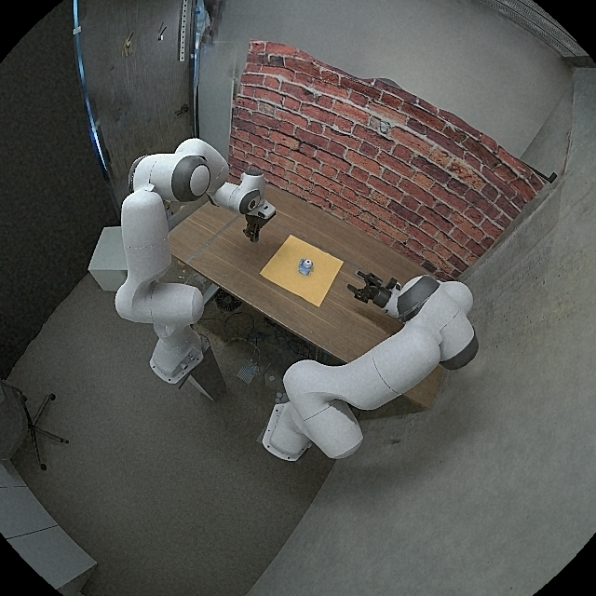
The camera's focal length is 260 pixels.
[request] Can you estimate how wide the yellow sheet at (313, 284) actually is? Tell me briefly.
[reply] For the yellow sheet at (313, 284), the width is 298 mm.
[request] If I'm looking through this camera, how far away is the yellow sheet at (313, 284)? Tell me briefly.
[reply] Measured from the camera, the yellow sheet at (313, 284) is 1172 mm away.
